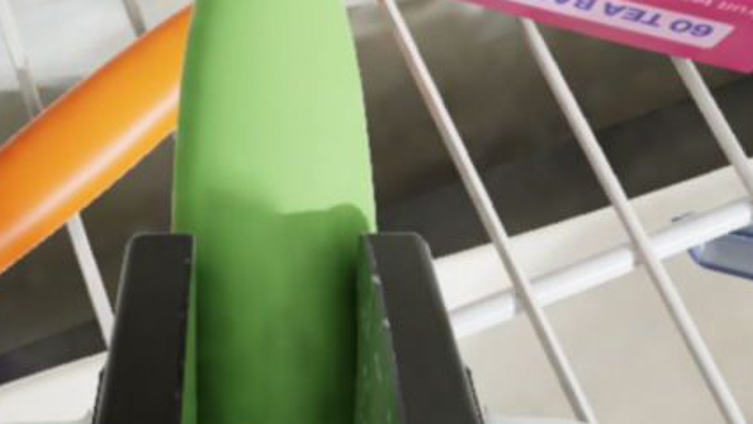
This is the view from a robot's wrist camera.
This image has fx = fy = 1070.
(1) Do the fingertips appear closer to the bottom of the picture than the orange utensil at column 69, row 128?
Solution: Yes.
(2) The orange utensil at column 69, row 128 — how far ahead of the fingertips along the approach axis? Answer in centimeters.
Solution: 9 cm.
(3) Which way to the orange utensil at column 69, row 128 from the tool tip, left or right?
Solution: Left.
